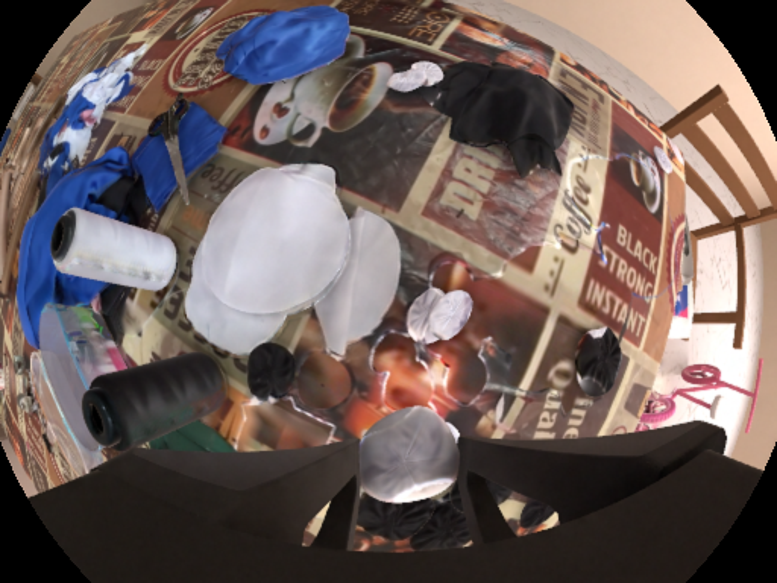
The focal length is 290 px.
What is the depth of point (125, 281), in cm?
13.8
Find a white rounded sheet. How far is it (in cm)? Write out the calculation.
Pixel: (374, 261)
Endpoints: (333, 350), (387, 221)
Span in pixels = √((387 - 333)² + (350 - 221)²) = 140 px
True span ≈ 9.3 cm
Distance = focal length × true span / span in pixels = 290 × 9.3 / 140 = 19.3 cm
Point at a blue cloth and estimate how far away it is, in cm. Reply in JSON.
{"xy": [264, 47], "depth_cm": 19.1}
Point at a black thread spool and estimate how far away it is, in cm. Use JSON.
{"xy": [193, 395], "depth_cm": 13.8}
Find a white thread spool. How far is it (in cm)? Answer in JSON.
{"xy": [73, 233], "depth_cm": 8.6}
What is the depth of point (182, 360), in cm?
14.9
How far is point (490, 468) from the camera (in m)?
0.055
